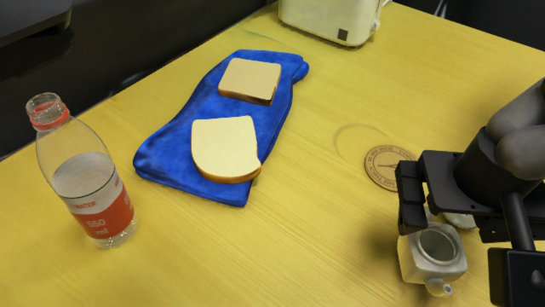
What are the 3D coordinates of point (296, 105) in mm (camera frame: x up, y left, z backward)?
(90, -45, -619)

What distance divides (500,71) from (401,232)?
1.830ft

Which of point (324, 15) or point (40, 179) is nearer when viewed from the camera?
point (40, 179)

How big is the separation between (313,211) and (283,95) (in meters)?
0.23

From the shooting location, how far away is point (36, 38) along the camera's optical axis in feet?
0.32

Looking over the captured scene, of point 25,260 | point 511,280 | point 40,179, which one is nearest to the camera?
point 511,280

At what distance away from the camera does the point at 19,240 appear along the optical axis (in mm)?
435

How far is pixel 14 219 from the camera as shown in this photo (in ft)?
1.49

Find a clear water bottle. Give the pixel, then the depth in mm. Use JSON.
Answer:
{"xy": [77, 166], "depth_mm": 313}

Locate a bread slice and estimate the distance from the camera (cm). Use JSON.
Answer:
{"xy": [226, 164], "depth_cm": 47.2}

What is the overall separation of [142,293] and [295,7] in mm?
638

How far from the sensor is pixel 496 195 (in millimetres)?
265

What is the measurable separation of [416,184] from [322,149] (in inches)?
9.51

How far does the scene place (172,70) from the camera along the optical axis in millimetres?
678

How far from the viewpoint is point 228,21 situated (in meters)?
0.78

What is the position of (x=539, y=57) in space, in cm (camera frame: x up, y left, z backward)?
(21.5, -60.0, -74.3)

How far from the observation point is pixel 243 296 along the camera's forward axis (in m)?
0.40

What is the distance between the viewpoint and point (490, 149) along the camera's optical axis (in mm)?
258

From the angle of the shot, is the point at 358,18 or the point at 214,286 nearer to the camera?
the point at 214,286
